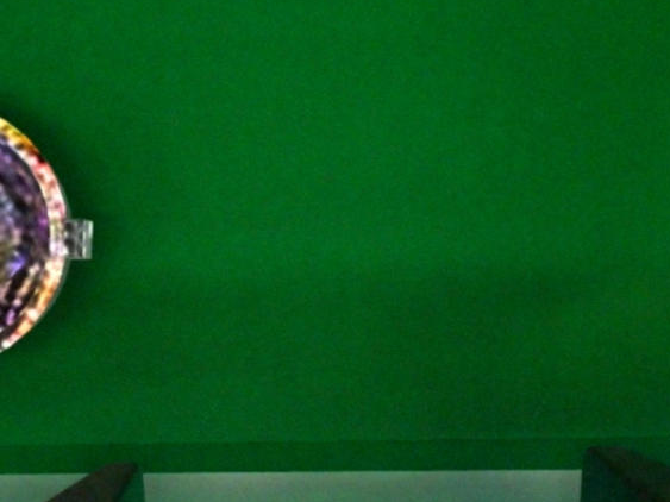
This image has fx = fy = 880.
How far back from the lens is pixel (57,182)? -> approximately 12.3 cm
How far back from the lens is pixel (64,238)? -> approximately 12.2 cm
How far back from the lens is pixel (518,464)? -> approximately 13.4 cm
